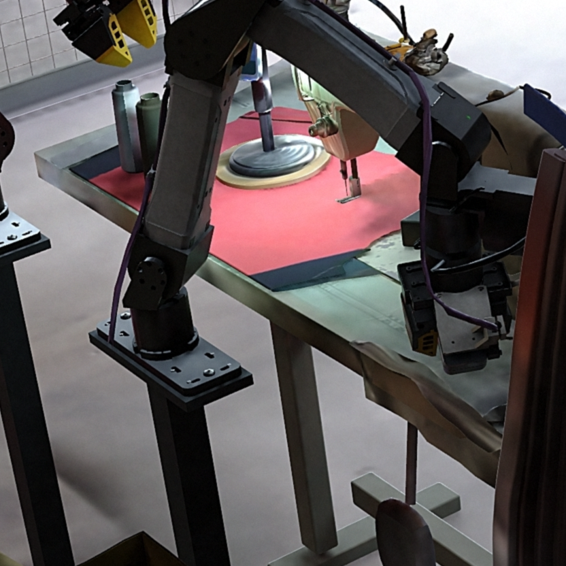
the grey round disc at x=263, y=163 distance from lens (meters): 2.50
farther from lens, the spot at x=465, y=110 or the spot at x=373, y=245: spot at x=373, y=245
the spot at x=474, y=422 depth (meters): 1.93
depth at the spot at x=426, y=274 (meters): 1.85
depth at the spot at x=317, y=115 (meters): 2.36
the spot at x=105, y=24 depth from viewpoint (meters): 2.39
